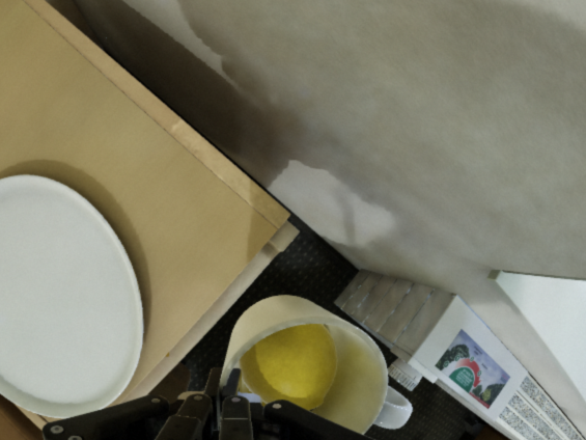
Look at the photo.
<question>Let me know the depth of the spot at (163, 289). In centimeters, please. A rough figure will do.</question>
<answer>30</answer>
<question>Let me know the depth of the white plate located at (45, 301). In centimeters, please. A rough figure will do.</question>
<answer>27</answer>
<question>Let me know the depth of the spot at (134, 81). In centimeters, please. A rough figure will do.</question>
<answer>29</answer>
